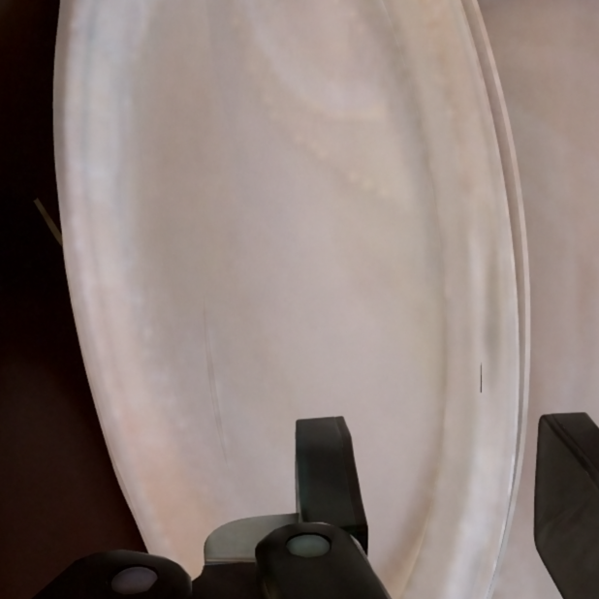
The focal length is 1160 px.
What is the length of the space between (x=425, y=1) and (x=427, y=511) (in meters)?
0.11

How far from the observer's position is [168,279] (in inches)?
14.95

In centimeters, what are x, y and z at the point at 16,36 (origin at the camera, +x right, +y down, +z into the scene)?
(-10.1, -9.4, 41.2)

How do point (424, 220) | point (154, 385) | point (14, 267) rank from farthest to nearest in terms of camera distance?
1. point (14, 267)
2. point (154, 385)
3. point (424, 220)

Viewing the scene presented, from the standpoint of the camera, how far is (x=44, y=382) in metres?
0.44

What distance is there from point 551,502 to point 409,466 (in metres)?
0.10

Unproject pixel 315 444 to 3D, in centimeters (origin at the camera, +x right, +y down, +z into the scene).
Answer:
(0.2, 1.9, 15.5)

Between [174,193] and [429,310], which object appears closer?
[429,310]

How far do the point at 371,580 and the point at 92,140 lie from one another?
0.31 meters

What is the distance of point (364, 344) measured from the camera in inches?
10.91

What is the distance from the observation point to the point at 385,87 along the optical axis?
25.5 centimetres

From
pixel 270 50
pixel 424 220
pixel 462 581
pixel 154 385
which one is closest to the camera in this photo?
pixel 462 581

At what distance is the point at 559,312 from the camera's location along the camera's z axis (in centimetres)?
27.5

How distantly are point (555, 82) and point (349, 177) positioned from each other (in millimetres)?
51

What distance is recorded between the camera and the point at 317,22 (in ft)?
0.91

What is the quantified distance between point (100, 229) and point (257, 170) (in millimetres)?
113

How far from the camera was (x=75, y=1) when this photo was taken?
374 mm

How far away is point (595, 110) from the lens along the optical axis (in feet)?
0.84

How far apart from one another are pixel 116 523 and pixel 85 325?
0.239 ft

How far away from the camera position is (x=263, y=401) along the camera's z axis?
0.33 meters

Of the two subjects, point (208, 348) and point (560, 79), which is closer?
point (560, 79)

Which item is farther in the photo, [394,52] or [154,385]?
[154,385]

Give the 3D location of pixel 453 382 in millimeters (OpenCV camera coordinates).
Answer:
(29, 16, 219)
